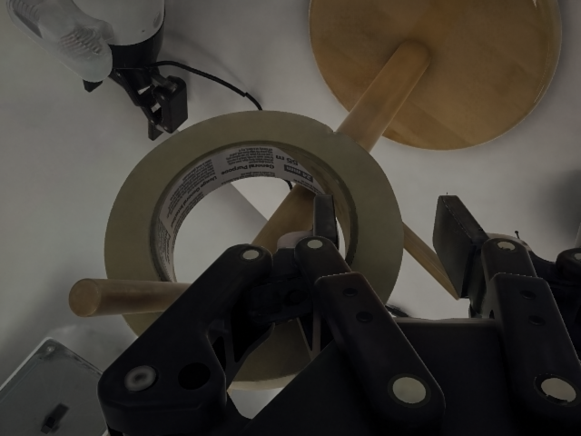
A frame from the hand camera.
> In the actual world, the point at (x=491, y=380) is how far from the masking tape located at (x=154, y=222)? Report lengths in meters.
approx 0.130 m
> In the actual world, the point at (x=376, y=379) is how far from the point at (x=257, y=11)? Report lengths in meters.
approx 0.335 m
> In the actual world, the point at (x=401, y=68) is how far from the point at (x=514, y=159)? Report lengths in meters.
approx 0.124 m
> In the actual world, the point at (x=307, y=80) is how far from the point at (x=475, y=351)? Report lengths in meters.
approx 0.320 m
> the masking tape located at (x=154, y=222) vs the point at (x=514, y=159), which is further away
It would be the point at (x=514, y=159).
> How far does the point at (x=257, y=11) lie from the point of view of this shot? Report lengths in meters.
Close to 0.346 m.
